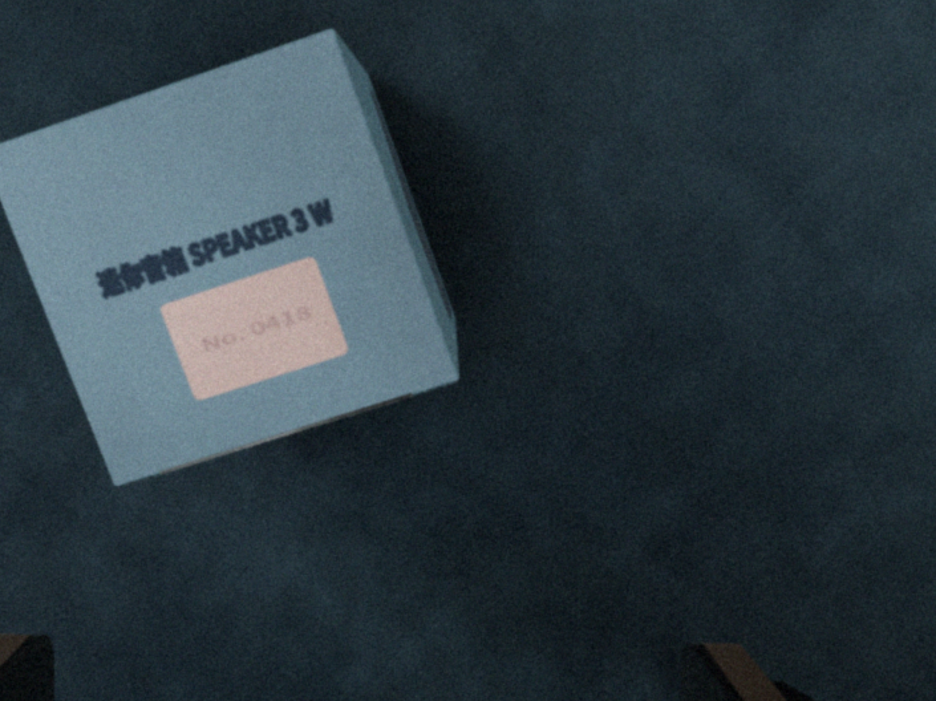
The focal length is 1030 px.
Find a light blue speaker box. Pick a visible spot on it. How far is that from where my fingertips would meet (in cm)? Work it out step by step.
Where the fingertips would meet: pixel (369, 687), depth ≈ 14.6 cm
Light blue speaker box: pixel (278, 264), depth ≈ 19.3 cm
Forward = object depth − fingertip depth = 19.3 − 14.6 = 4.7 cm
Right of the fingertips ≈ -2.0 cm
Down from the fingertips ≈ -6.3 cm
Distance = √(forward² + right² + down²) = √(4.7² + (-2.0)² + (-6.3)²) = 8.1 cm
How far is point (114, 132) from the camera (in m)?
0.19
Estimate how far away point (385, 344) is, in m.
0.20
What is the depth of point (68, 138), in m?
0.19
